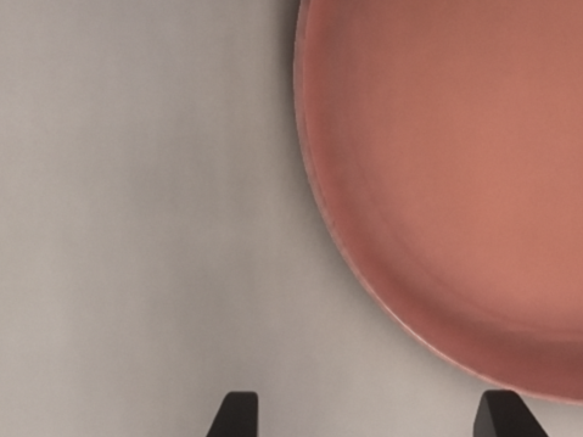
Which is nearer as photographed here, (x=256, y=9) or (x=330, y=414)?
(x=256, y=9)

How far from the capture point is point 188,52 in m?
0.271

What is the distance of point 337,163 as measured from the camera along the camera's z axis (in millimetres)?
270

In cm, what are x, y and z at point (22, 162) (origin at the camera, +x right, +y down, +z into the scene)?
(-8.1, -1.7, 27.0)

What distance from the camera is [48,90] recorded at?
0.267 m

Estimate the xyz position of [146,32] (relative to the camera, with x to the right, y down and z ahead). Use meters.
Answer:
(-0.043, -0.056, 0.268)

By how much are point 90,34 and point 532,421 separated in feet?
0.646

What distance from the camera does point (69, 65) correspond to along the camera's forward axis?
26.7cm

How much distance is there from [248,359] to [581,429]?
0.381ft

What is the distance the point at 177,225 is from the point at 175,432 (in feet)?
0.222

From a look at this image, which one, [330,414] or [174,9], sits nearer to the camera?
[174,9]

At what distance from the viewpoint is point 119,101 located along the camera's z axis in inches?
10.65

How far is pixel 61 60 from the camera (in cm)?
26.7

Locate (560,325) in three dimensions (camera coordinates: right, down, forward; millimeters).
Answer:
(87, 35, 292)

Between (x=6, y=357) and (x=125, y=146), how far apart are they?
0.249 feet

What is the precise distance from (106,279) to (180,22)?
82 mm

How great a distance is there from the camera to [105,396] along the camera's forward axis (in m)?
0.284

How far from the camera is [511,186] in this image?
0.934 feet

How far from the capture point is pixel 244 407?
4.37 inches

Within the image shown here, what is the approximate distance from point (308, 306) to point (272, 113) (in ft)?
0.204
